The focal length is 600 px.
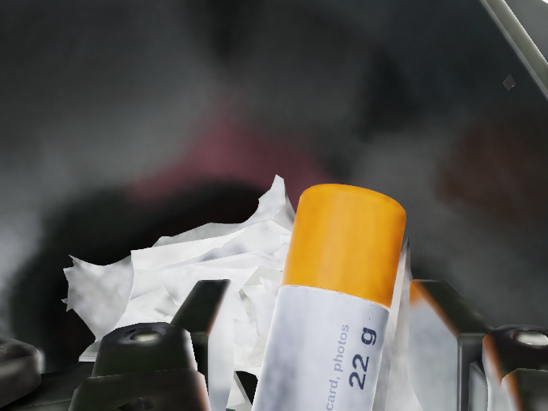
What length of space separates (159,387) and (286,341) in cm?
8.0

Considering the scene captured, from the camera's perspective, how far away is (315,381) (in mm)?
125

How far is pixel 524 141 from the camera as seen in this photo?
11.3cm

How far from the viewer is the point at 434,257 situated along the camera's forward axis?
160 millimetres

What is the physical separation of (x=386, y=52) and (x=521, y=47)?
0.04 m

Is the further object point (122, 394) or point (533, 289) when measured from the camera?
point (533, 289)

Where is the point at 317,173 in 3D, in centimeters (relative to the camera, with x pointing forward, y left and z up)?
(20.6, -1.5, 1.1)

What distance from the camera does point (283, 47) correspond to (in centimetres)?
15.8

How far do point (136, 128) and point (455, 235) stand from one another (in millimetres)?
89

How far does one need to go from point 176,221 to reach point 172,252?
0.07m

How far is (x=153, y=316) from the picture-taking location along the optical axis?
0.676 feet

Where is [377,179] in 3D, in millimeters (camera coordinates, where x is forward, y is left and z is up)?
(171, -30, 8)

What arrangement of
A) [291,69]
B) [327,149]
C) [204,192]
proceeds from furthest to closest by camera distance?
[204,192] → [327,149] → [291,69]

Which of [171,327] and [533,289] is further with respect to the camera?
[533,289]

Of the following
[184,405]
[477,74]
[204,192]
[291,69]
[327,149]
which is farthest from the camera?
[204,192]

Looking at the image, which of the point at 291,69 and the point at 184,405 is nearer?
the point at 184,405

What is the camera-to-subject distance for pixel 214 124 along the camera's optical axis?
0.609 ft

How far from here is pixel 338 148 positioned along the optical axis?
18.5cm

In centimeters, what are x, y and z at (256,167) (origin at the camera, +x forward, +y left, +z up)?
(22.0, 0.6, 1.4)

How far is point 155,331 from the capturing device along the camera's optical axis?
0.262 feet

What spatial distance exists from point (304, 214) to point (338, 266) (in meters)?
0.02

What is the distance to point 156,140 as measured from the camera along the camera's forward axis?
6.95 inches

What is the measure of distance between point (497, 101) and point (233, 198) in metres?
0.14
